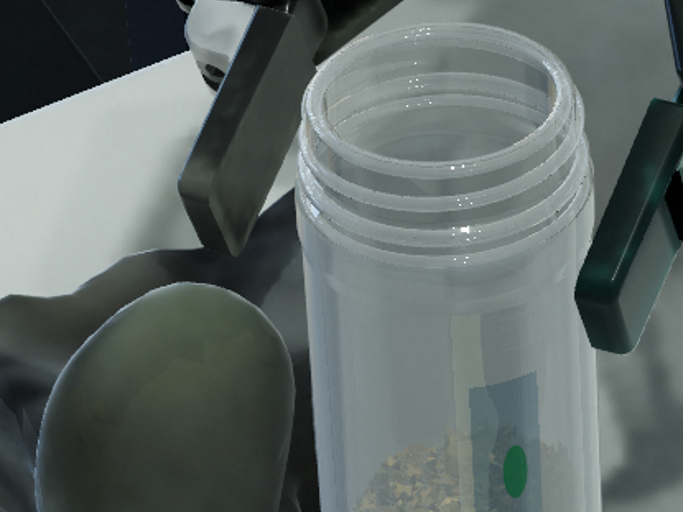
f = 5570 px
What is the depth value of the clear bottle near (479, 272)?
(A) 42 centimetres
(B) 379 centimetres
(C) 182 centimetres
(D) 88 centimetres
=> (D)
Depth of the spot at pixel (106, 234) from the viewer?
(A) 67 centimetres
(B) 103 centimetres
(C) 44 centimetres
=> (B)
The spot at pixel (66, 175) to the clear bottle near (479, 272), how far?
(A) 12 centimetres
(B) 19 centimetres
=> (B)
